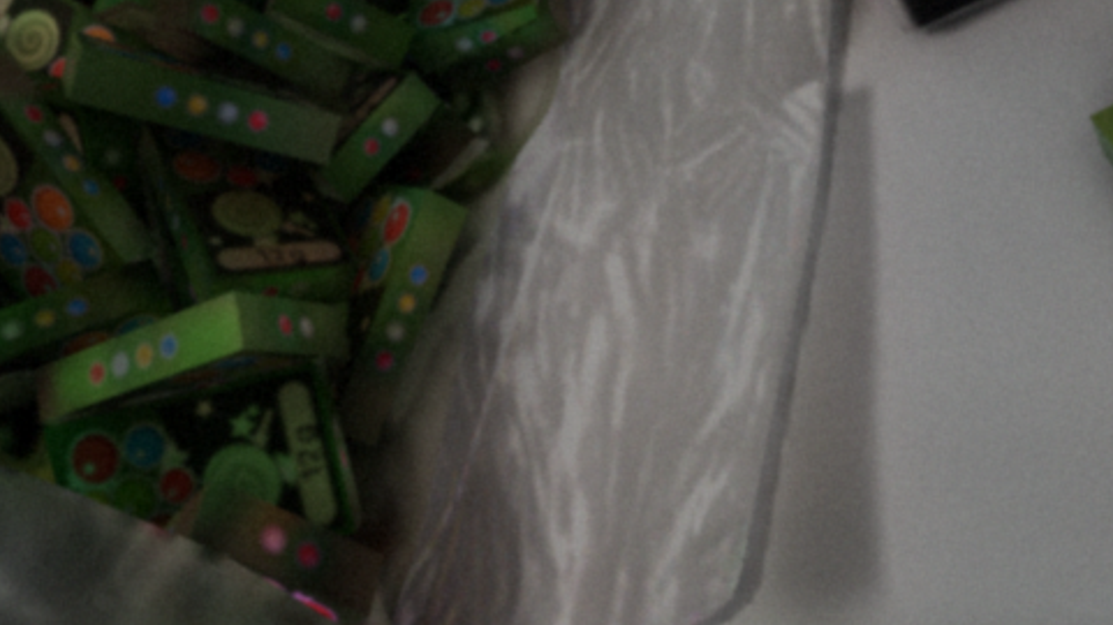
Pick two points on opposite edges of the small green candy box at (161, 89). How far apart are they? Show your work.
True size ~ 7.9 cm
Edge pixels: (65, 63), (335, 137)
Size in pixels = sqrt((335 - 65)**2 + (137 - 63)**2) = 280 px
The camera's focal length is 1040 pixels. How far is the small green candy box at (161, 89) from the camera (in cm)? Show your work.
Distance from the camera = focal length * true size / size in pixels = 1040 * 7.9 / 280 = 29.3 cm
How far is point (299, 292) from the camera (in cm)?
31.0
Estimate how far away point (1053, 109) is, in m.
0.24
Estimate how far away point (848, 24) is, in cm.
28.8
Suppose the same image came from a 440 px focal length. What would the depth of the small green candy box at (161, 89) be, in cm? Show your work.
Distance from the camera = focal length * true size / size in pixels = 440 * 7.9 / 280 = 12.4 cm
